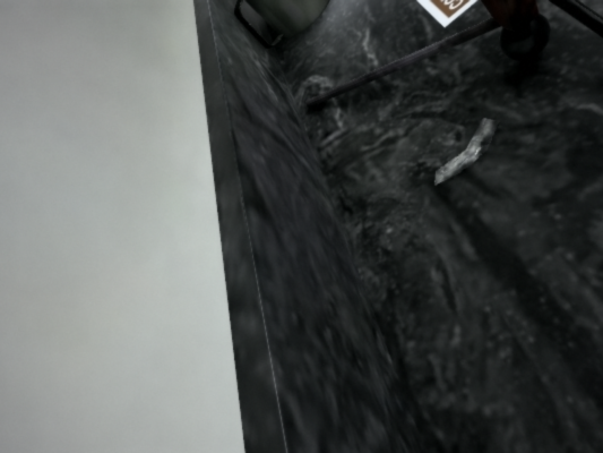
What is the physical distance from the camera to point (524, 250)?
0.663 feet

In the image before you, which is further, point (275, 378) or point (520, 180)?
point (520, 180)

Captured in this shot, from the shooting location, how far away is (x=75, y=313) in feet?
0.379

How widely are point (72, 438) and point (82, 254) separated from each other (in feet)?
0.173

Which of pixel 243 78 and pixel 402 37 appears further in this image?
pixel 402 37

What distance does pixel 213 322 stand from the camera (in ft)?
0.509

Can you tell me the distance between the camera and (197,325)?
14.8cm

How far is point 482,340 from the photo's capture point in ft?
0.649

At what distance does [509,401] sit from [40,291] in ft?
0.612

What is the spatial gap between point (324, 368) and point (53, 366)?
9.5 cm

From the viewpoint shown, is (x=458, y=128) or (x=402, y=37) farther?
(x=402, y=37)

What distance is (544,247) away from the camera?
0.196 meters

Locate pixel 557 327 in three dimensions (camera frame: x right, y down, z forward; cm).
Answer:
(11.5, 4.6, 17.9)

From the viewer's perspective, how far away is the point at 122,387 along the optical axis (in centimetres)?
11.3

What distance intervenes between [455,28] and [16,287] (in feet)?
1.018

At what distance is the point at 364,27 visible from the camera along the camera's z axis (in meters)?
0.372

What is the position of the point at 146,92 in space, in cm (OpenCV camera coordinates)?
(-7.9, -6.9, 21.5)

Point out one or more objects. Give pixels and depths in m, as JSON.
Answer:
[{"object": "cup", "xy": [285, 17], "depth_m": 0.425}]
